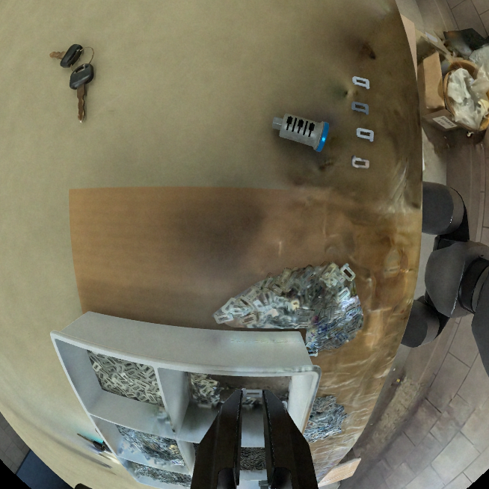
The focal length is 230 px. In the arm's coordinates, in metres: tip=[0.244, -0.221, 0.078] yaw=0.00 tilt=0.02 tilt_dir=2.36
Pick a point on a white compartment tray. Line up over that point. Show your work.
White compartment tray: at (239, 359)
Spot straight below the gripper: (252, 352)
Gap right in the image ≈ -0.007 m
Gap up in the image ≈ 0.017 m, ignoring height (the point only appears below the landing spot because of the viewpoint)
Image right, in the arm's axes = (cos(yaw), sin(yaw)) = (cos(0.00), sin(0.00)) = (1.000, 0.000)
Image up, in the arm's axes = (-sin(yaw), cos(yaw)) = (0.000, 1.000)
Move = gap right × image right + gap up × image up = -0.007 × (1.000, 0.000) + 0.017 × (0.000, 1.000) = (-0.007, 0.017) m
Goal = tip + move = (0.244, -0.221) + (-0.007, 0.017) = (0.237, -0.204) m
Length of the move = √((-0.007)² + 0.017²) = 0.018 m
Lined up before moving (within 0.02 m)? 0.018 < 0.02, so yes
